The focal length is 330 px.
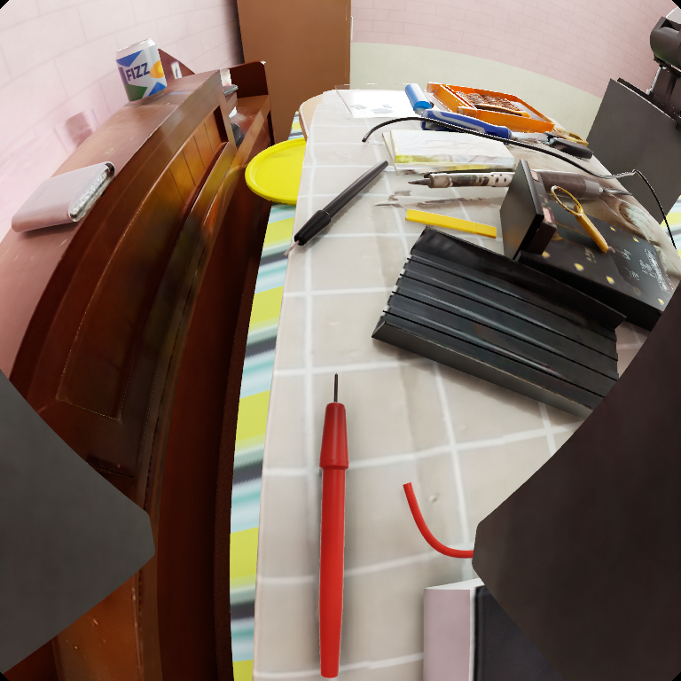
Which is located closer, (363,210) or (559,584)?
(559,584)

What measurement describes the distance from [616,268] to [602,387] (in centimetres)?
7.6

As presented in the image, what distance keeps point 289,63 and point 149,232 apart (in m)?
1.280

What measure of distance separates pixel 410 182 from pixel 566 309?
0.358 feet

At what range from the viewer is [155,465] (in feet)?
0.917

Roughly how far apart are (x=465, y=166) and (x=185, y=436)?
1.405 ft

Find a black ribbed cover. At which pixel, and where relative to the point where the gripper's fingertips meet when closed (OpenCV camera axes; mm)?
(450, 324), offset (56, -53, 78)

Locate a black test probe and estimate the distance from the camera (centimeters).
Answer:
(326, 213), 16.5 centimeters

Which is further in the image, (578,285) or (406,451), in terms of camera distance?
(578,285)

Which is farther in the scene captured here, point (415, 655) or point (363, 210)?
point (363, 210)

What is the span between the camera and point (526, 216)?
134mm

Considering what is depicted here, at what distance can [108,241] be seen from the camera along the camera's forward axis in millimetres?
216

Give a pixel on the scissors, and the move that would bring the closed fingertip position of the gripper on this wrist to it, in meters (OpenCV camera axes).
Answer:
(548, 137), offset (0.230, -0.262, 0.194)

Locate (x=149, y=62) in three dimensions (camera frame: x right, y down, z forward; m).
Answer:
(-0.262, -0.381, 0.278)

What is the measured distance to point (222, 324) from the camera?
54.7cm

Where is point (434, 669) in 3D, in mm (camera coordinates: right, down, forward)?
(30, 106, 65)

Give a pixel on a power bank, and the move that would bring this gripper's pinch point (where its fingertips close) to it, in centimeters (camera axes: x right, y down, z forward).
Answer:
(58, 198), offset (-21.0, -15.5, 11.0)

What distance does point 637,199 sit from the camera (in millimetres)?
334

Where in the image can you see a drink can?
(148, 69)

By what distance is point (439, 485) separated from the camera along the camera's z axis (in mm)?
106

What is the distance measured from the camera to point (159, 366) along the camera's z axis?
30.6 cm

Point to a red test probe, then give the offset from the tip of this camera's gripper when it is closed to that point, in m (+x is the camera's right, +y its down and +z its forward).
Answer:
[332,590], offset (0.005, 0.032, 0.021)

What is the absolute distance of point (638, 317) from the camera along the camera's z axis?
0.136 meters
